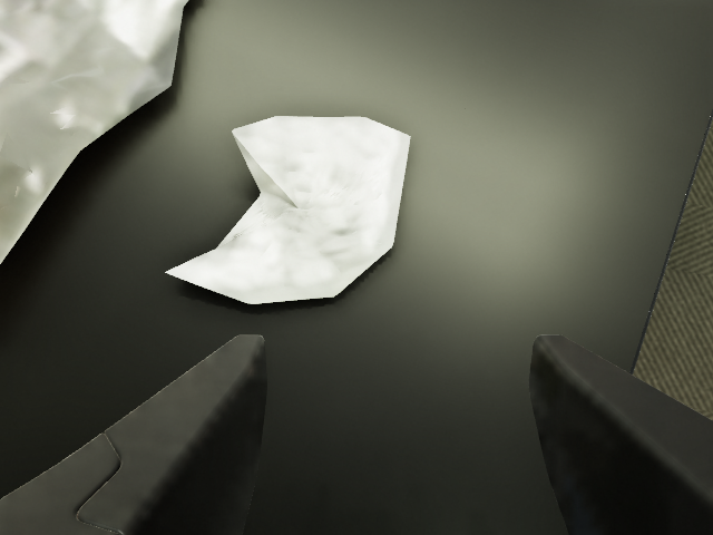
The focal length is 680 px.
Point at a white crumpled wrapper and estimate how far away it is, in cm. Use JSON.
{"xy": [311, 225], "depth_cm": 22.9}
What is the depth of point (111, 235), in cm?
23.7
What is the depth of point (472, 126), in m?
0.244
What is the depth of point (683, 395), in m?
0.951
